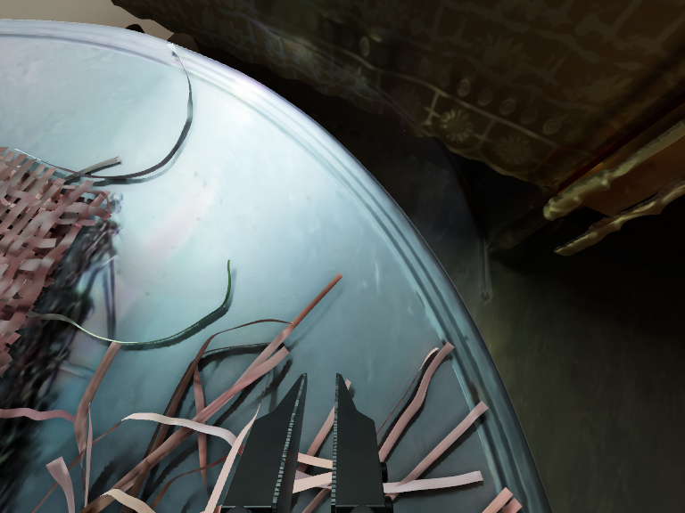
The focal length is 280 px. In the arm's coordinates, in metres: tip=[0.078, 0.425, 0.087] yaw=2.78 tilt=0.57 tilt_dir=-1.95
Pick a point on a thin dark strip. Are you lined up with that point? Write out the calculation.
Thin dark strip: at (183, 138)
Going straight down, the gripper lands at: (328, 365)
Error right in the image ≈ -0.142 m
Error up in the image ≈ 0.205 m
Image right, in the arm's axes = (cos(yaw), sin(yaw)) = (cos(2.78), sin(2.78)) = (-0.935, 0.354)
Image up, in the arm's axes = (-sin(yaw), cos(yaw)) = (-0.354, -0.935)
Move = error right · image right + error up · image up = -0.142 · (-0.935, 0.354) + 0.205 · (-0.354, -0.935) = (0.060, -0.242) m
Target = tip + move = (0.078, 0.425) + (0.060, -0.242) = (0.138, 0.183) m
Length of the move = √(0.060² + (-0.242)²) = 0.249 m
Lined up (within 0.02 m)? 0.249 ≥ 0.02, so no
